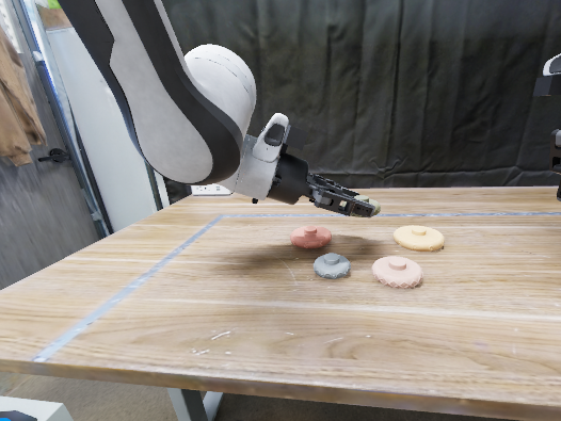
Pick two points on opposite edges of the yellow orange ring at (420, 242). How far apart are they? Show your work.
Real span ≈ 9.2 cm
Edge pixels: (393, 238), (444, 238)
Span in pixels = 444 - 393 = 51 px
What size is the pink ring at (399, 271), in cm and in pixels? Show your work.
Real span ≈ 7.4 cm
Edge pixels: (372, 268), (423, 276)
Span in pixels = sqrt((423 - 372)^2 + (276 - 268)^2) = 52 px
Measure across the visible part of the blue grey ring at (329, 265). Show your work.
Real span ≈ 5.9 cm
Edge pixels: (313, 265), (350, 265)
Span in pixels = 350 - 313 = 37 px
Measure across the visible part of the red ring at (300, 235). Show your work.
Real span ≈ 8.2 cm
Edge pixels: (290, 237), (331, 237)
Span in pixels = 331 - 290 = 41 px
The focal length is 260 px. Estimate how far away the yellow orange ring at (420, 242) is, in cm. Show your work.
Distance = focal length * real span / span in pixels = 260 * 9.2 / 51 = 46.9 cm
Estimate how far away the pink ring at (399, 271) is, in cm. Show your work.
Distance = focal length * real span / span in pixels = 260 * 7.4 / 52 = 37.0 cm
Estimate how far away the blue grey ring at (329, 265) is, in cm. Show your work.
Distance = focal length * real span / span in pixels = 260 * 5.9 / 37 = 41.5 cm
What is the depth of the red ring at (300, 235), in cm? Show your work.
Distance = focal length * real span / span in pixels = 260 * 8.2 / 41 = 52.0 cm
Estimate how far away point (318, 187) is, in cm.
39.5
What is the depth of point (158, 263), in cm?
48.9
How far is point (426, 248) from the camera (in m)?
0.479
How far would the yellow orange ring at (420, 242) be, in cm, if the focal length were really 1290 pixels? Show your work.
Distance = focal length * real span / span in pixels = 1290 * 9.2 / 51 = 232.7 cm
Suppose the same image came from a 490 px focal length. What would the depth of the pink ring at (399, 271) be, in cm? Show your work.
Distance = focal length * real span / span in pixels = 490 * 7.4 / 52 = 69.7 cm
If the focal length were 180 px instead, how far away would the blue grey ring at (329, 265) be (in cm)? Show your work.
Distance = focal length * real span / span in pixels = 180 * 5.9 / 37 = 28.7 cm
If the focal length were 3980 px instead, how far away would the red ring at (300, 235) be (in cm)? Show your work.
Distance = focal length * real span / span in pixels = 3980 * 8.2 / 41 = 796.0 cm
